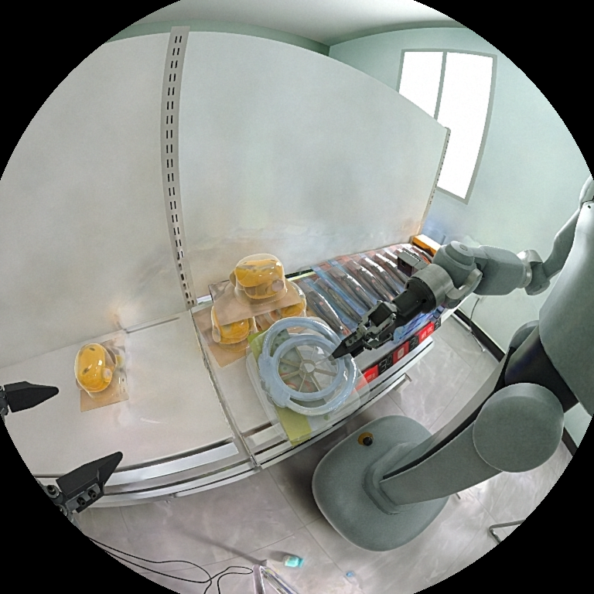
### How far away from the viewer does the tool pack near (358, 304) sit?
48.8 centimetres.

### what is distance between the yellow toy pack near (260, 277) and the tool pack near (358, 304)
24.0 centimetres.

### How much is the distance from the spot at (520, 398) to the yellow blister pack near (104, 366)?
60.5 centimetres.

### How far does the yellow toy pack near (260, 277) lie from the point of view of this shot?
36.9 centimetres.

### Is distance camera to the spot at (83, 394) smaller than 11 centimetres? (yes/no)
No.

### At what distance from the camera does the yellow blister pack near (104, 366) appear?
26.4 centimetres.

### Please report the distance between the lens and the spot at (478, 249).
33.1 centimetres.

